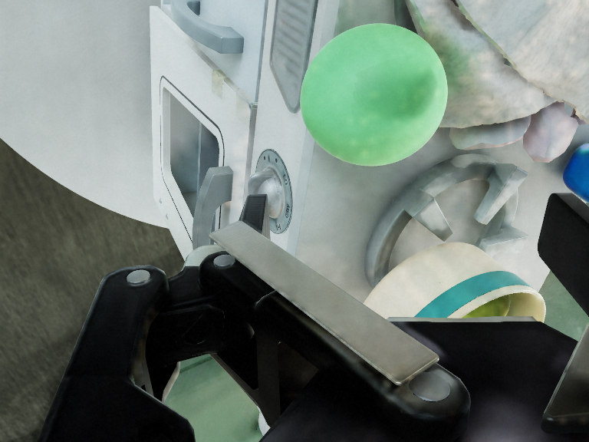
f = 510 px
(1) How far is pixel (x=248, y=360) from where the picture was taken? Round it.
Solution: 5 inches.
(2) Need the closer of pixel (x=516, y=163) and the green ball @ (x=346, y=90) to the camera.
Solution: The green ball @ (x=346, y=90).
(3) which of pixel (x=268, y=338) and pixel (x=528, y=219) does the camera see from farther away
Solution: Pixel (x=528, y=219).
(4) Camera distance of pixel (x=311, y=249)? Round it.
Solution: 13 inches.
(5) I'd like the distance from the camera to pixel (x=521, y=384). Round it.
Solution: 3 inches.
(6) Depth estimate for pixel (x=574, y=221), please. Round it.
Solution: 6 inches.
